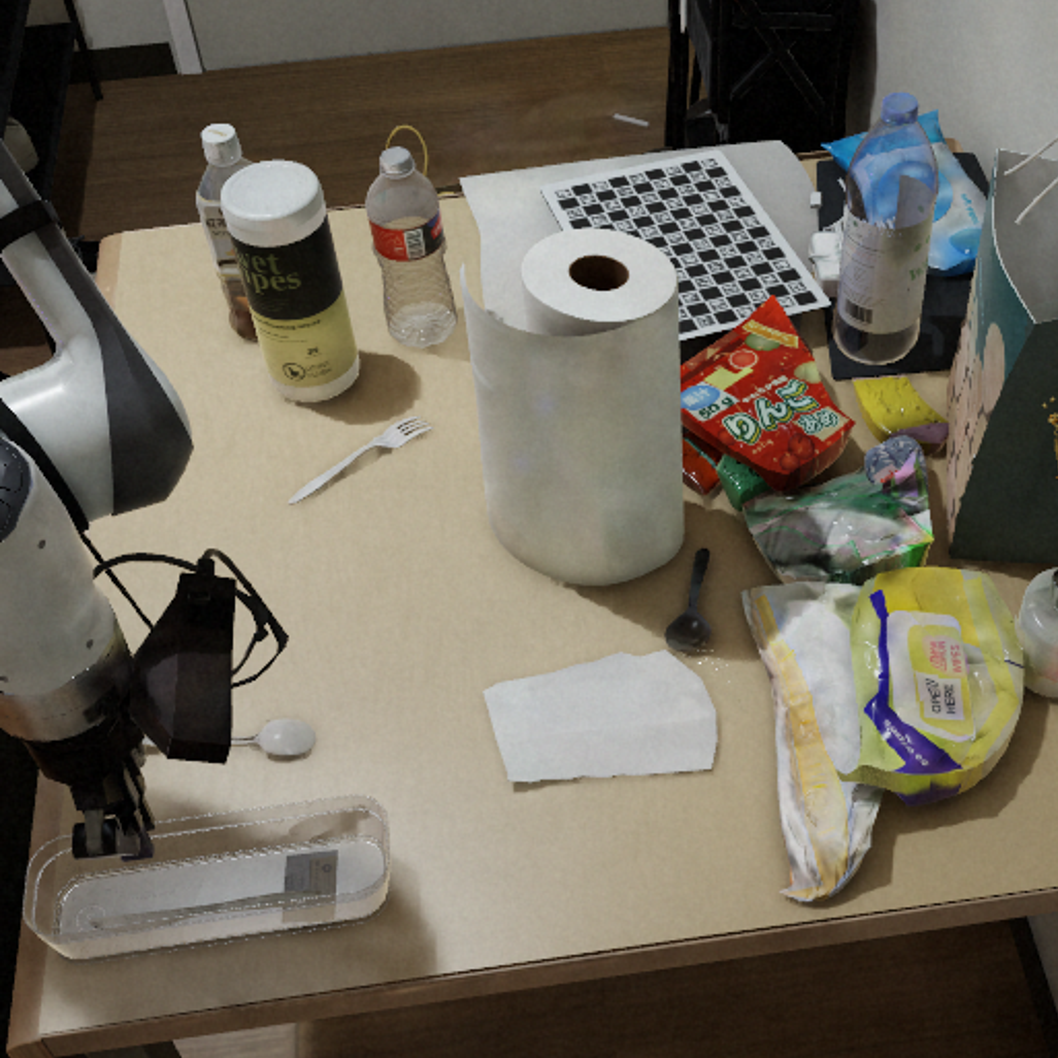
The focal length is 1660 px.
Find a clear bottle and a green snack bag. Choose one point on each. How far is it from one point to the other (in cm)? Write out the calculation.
Clear bottle: pixel (900, 242), depth ~ 144.3 cm
Green snack bag: pixel (869, 529), depth ~ 135.7 cm
Offset across the image ~ 25.3 cm
Depth offset = 144.3 - 135.7 = 8.6 cm
Total distance = sqrt(offset across the image**2 + depth offset**2) = sqrt(25.3**2 + 8.6**2) = 26.7 cm
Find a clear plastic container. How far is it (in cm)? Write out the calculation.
Pixel: (285, 836)
Edge pixels: (23, 907), (389, 853)
Span in pixels = sqrt((389 - 23)**2 + (907 - 853)**2) = 370 px
True span ~ 25.5 cm
Depth = focal length * true span / span in pixels = 1660 * 25.5 / 370 = 114.4 cm
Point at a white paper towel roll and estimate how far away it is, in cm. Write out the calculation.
Pixel: (576, 504)
Edge pixels: (478, 420), (680, 396)
Span in pixels = sqrt((680 - 478)**2 + (420 - 396)**2) = 203 px
True span ~ 16.2 cm
Depth = focal length * true span / span in pixels = 1660 * 16.2 / 203 = 132.5 cm
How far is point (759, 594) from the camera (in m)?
1.36
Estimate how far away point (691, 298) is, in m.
1.57
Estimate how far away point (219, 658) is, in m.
1.02
